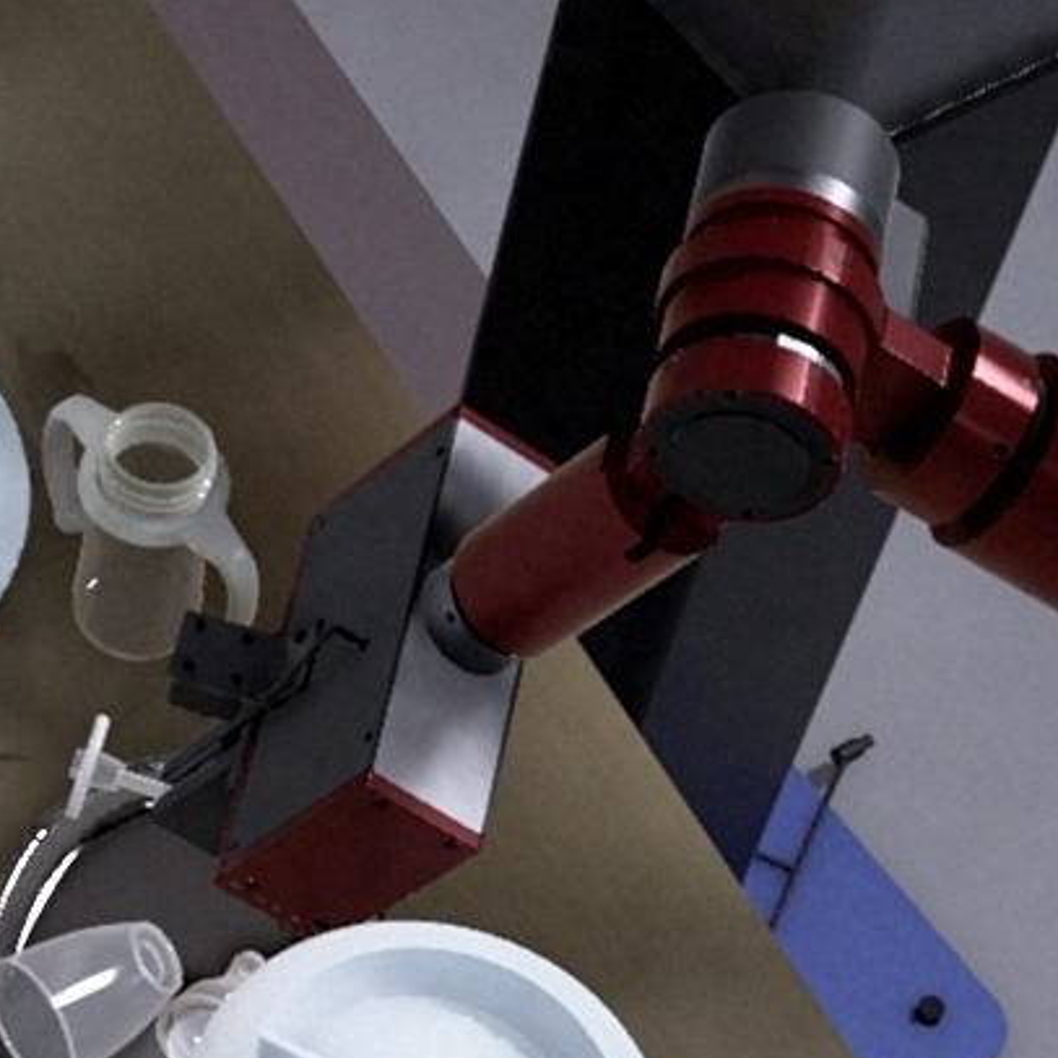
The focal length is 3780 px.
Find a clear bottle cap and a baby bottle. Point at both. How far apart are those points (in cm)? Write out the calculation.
Clear bottle cap: pixel (74, 976), depth ~ 124.3 cm
Baby bottle: pixel (183, 523), depth ~ 130.6 cm
Gap across the image ~ 15.6 cm
Depth gap = 130.6 - 124.3 = 6.3 cm
Straight-line distance = sqrt(gap across the image**2 + depth gap**2) = sqrt(15.6**2 + 6.3**2) = 16.8 cm
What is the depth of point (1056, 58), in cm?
153.9
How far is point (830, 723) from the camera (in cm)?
231.9
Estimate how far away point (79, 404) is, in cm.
133.5
